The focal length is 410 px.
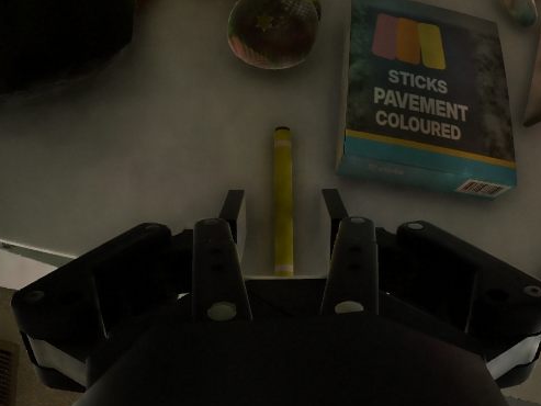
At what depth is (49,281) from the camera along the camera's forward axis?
0.311 feet

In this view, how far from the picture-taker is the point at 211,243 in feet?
0.36

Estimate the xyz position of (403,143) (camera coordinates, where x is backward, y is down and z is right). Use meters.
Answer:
(-0.169, -0.025, 0.057)

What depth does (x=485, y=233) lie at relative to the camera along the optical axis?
0.610 ft

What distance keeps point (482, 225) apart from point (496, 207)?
0.044ft

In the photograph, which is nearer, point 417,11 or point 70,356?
point 70,356

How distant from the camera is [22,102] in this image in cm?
21.1

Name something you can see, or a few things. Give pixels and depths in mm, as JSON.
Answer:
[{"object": "yellow stick", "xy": [281, 250], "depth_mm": 179}]

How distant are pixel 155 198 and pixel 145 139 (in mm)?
32

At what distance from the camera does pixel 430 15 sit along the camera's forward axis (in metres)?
0.19

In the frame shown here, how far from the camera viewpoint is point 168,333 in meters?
0.04

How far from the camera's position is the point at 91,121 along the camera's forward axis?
8.12 inches

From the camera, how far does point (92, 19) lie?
0.17 meters

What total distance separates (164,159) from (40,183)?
2.79 inches

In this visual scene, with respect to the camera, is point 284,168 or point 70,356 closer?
point 70,356

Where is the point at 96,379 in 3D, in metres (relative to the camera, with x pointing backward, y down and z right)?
(-0.068, 0.033, -0.033)

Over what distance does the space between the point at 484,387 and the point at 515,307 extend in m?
0.05
